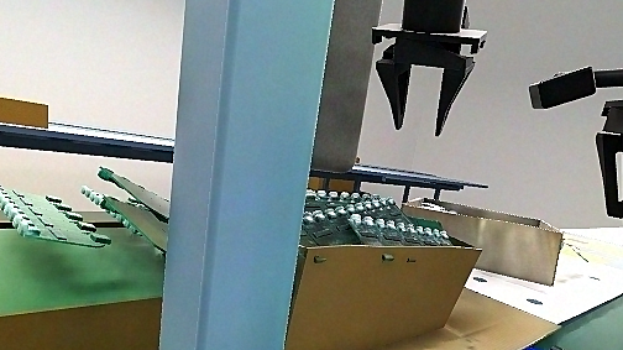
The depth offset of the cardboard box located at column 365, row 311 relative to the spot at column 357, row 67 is -30 cm.
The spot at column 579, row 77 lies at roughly 32 cm from the camera.
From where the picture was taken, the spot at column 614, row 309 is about 49 cm away.
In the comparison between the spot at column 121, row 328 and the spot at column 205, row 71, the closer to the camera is the spot at column 205, row 71.
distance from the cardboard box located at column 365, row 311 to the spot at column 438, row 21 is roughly 27 cm
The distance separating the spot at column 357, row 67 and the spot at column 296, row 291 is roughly 40 cm.
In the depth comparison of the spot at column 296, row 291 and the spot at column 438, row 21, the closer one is the spot at column 296, row 291.
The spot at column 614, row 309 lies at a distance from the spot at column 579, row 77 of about 37 cm.
